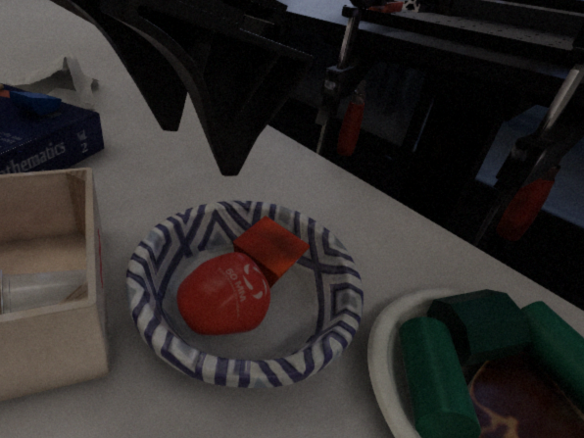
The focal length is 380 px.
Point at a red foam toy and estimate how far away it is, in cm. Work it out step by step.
Location: (212, 285)
Opposite edges: (183, 318), (265, 277)
Size in pixels = √((265 - 183)² + (318 - 277)²) = 92 px
Actual size ≈ 5.5 cm
Depth = focal length · actual size / size in pixels = 380 · 5.5 / 92 = 22.7 cm
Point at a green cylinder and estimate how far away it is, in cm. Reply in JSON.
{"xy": [557, 338], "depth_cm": 21.9}
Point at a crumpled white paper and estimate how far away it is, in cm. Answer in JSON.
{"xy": [82, 90], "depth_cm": 50.3}
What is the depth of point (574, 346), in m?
0.214
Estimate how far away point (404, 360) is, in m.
0.221
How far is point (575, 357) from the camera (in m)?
0.211
